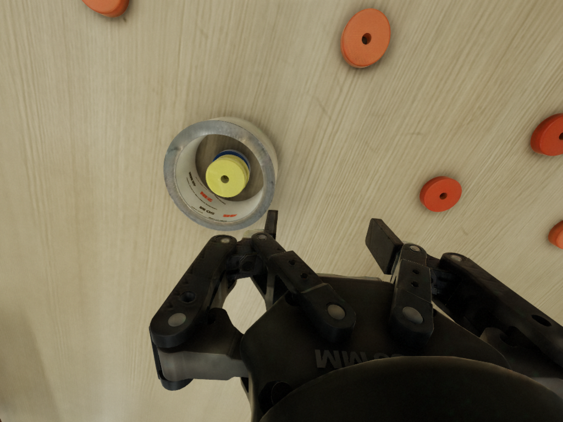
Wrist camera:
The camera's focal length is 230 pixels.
> Report the depth value at the grey tape roll at (207,213). Use inches. Number only.
8.3
> Report the depth value at the orange disc at (432,193). Use inches. Number only.
9.0
> Report the depth value at the yellow disc at (239,182). Use inches. Number only.
8.2
> Report the depth value at the spot at pixel (418,273). Use inches. Number only.
3.7
> Report the depth value at the spot at pixel (194,88). Use inches. Number only.
8.0
> Report the depth value at the spot at pixel (252,107). Use inches. Number only.
8.2
> Distance of the spot at pixel (252,107) relative to the orange disc at (432,193)? Use inches. Number only.
7.7
